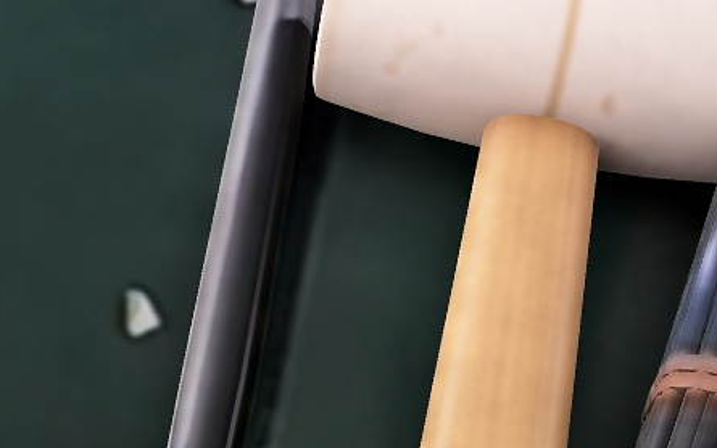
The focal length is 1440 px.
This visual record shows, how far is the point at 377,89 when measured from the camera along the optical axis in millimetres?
258

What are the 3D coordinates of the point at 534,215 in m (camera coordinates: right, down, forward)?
(0.030, -0.002, 0.245)

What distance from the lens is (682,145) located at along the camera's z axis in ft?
0.84

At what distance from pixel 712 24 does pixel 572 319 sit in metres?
0.06

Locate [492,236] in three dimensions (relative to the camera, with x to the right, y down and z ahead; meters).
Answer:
(0.023, 0.002, 0.244)

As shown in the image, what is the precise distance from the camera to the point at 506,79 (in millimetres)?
251

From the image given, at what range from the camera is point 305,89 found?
0.29 m

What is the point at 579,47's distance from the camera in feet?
0.81

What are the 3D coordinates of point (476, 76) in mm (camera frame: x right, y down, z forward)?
(21, -26, 251)

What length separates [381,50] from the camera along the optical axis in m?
0.25

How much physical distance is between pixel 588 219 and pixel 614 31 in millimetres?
33

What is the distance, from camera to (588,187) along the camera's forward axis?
251mm

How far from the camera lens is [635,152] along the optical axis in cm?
25.8

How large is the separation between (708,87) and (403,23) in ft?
0.18

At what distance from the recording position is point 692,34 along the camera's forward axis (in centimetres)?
24.8

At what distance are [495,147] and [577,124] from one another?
0.050 feet
